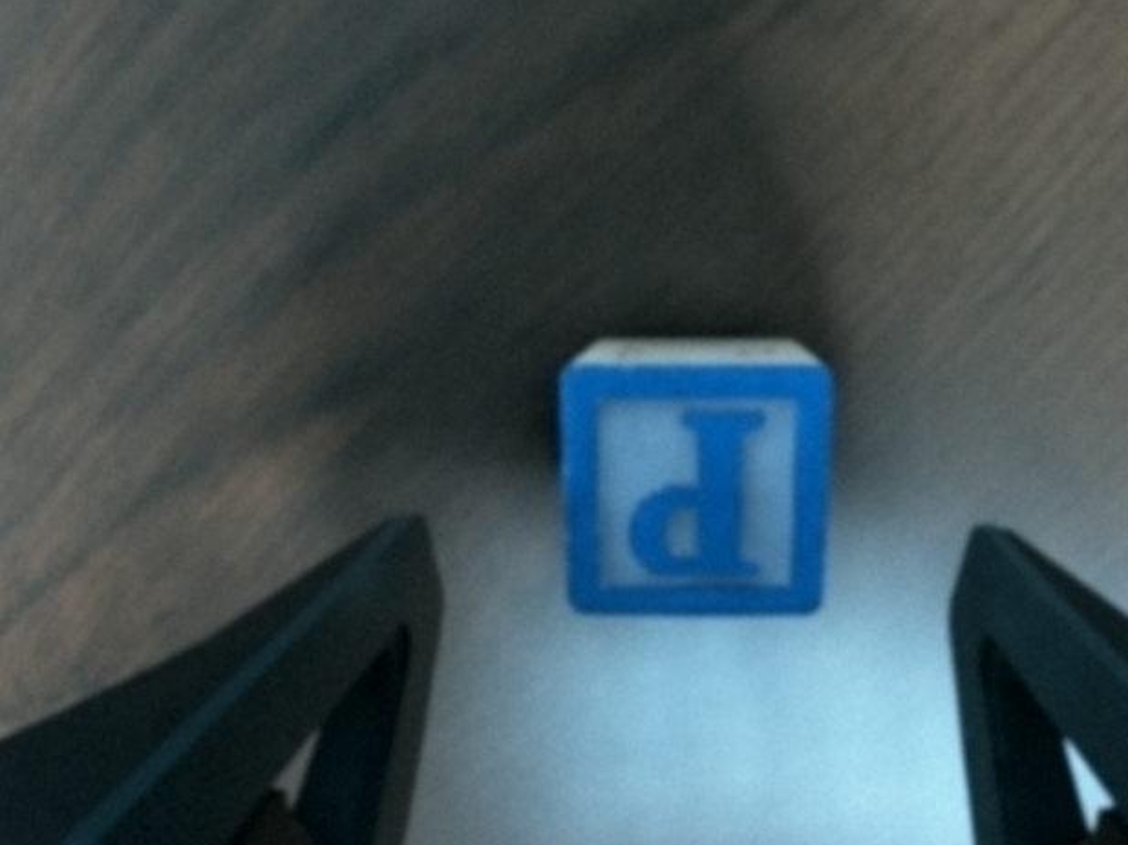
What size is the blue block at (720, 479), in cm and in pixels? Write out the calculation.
True size ~ 3.0 cm
Opposite edges: (563, 479), (828, 479)
Apparent size = 828 - 563 = 265 px
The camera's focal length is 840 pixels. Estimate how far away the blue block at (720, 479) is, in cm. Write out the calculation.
Depth = focal length * true size / apparent size = 840 * 3.0 / 265 = 9.5 cm
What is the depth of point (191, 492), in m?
0.127
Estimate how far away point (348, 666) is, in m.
0.067
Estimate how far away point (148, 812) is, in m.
0.037
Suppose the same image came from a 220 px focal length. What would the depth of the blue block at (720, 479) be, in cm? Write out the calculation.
Depth = focal length * true size / apparent size = 220 * 3.0 / 265 = 2.5 cm
